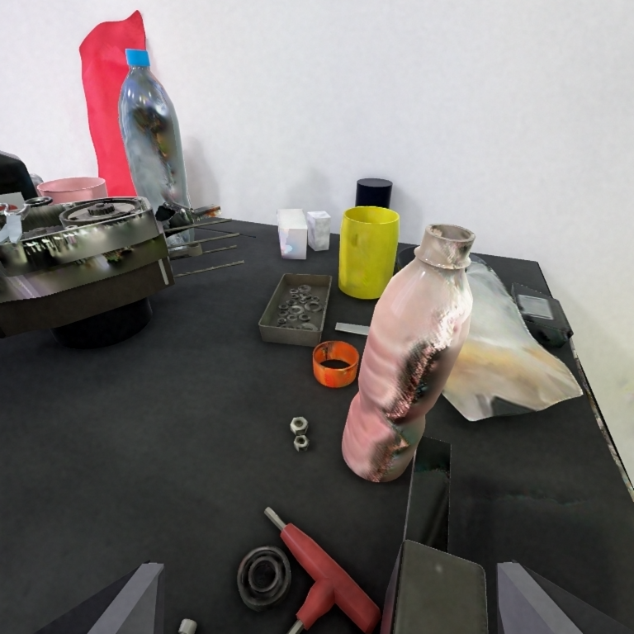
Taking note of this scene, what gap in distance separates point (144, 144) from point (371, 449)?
1.803 feet

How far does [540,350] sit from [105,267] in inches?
18.51

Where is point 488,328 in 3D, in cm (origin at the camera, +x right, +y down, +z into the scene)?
(17.4, 1.2, 36.0)

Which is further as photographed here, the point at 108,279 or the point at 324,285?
the point at 324,285

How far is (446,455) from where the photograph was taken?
0.917 feet

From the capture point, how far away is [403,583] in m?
0.173

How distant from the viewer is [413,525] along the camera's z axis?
235 millimetres

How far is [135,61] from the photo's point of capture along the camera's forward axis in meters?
0.507

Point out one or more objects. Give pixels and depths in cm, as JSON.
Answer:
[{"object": "pink drink bottle", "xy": [408, 334], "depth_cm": 20.5}, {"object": "large water bottle", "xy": [151, 166], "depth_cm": 56.0}, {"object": "grey engine crankcase", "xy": [81, 275], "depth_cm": 37.7}]

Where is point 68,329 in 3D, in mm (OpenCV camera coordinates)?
(-287, 15, 409)

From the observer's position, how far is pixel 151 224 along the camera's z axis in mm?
403

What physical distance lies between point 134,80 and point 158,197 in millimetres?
163

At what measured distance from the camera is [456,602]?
0.547 ft

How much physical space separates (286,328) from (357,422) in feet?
0.600

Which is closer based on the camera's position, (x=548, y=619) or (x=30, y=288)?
(x=548, y=619)

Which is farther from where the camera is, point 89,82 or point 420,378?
point 89,82

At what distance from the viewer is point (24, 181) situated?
0.483 meters

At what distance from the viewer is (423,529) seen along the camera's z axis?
23.3 centimetres
